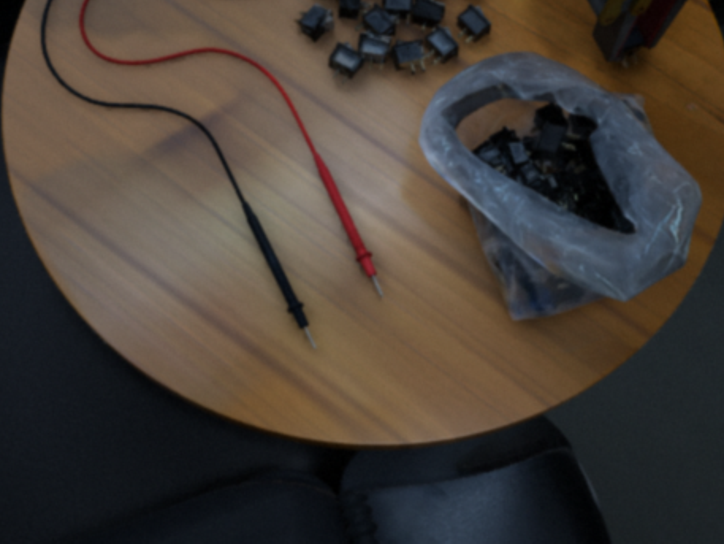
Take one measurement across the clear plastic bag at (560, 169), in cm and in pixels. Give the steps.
Real size ~ 16.0 cm
Endpoints: (499, 54), (630, 299)
Size in the image = sqrt((630 - 499)**2 + (299 - 54)**2) = 278 px
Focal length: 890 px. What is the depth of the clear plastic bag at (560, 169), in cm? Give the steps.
Depth = focal length * real size / size in the image = 890 * 16.0 / 278 = 51.2 cm
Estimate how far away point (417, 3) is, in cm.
59.2
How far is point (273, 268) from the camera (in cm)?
52.7
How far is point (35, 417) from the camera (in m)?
0.634
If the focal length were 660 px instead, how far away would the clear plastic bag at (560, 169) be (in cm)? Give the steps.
Depth = focal length * real size / size in the image = 660 * 16.0 / 278 = 38.0 cm
